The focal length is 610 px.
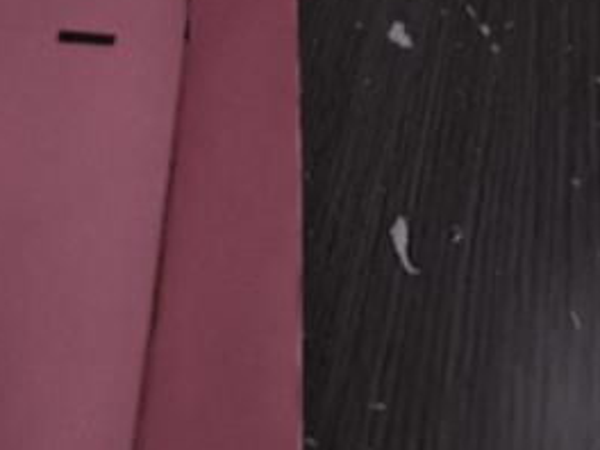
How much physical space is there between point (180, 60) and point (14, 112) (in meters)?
0.05

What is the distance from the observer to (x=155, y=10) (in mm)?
184

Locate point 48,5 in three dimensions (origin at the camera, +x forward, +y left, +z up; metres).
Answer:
(0.181, 0.072, 0.062)

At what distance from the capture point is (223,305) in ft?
0.40

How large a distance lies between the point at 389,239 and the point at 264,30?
6.1 centimetres

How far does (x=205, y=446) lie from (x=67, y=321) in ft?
0.15

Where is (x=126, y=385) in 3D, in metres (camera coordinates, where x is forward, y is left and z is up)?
(0.123, 0.036, -0.033)

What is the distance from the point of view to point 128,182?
15.1 centimetres

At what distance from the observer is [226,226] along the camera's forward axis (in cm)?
13.1

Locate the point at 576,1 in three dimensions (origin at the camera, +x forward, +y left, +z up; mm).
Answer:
(208, -93, 75)

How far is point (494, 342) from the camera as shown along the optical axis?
0.14 metres

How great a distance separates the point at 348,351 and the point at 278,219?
0.03m

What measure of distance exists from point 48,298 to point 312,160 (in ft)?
0.24

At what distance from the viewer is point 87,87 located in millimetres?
166

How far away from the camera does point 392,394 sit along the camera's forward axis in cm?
12.8

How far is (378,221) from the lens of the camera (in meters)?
0.15

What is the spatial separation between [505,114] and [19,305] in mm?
137

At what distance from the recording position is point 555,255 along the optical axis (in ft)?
0.50
